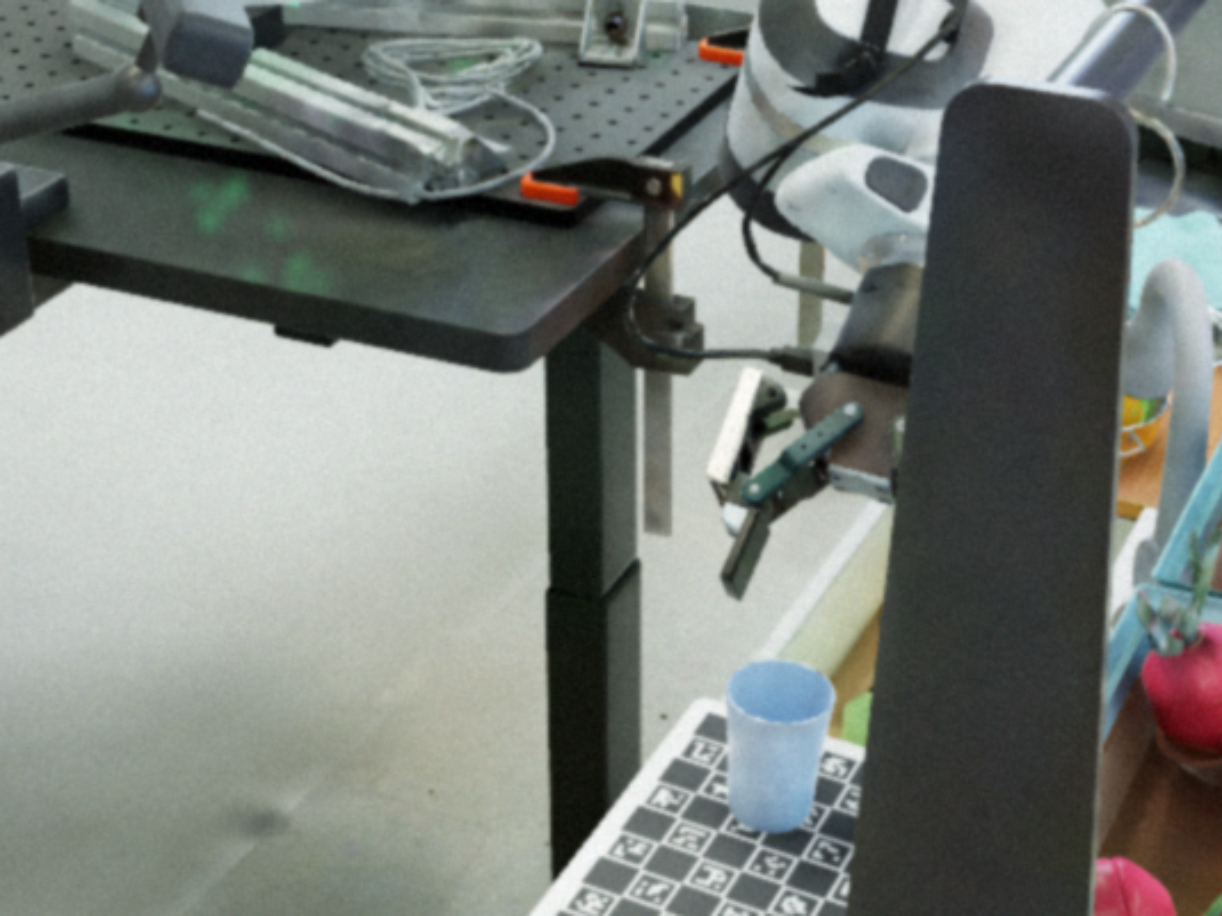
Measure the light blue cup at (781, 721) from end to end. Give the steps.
Real size: about 7.7 cm
Edges: (781, 660), (781, 830)
Apparent size = 830 - 660 = 170 px
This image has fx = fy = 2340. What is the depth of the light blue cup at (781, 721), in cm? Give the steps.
Depth = focal length * real size / apparent size = 2340 * 7.7 / 170 = 106.0 cm
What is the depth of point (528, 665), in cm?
225.9
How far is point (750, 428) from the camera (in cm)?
108.6
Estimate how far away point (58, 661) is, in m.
2.252
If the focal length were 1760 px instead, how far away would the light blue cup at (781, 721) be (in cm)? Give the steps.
Depth = focal length * real size / apparent size = 1760 * 7.7 / 170 = 79.7 cm
